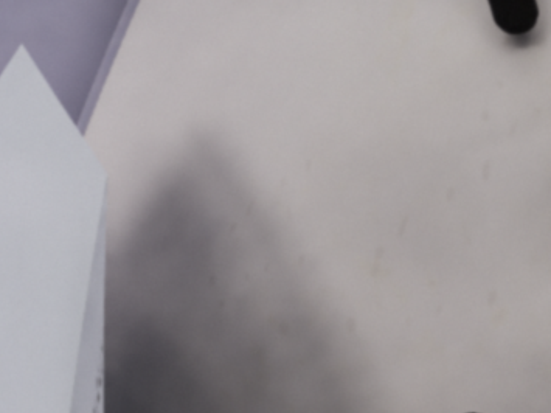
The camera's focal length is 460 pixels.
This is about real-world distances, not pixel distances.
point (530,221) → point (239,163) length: 0.133 meters
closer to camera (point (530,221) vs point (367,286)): point (530,221)
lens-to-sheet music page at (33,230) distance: 0.139 meters
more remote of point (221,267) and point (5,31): point (5,31)
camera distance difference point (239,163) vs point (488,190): 0.080 meters
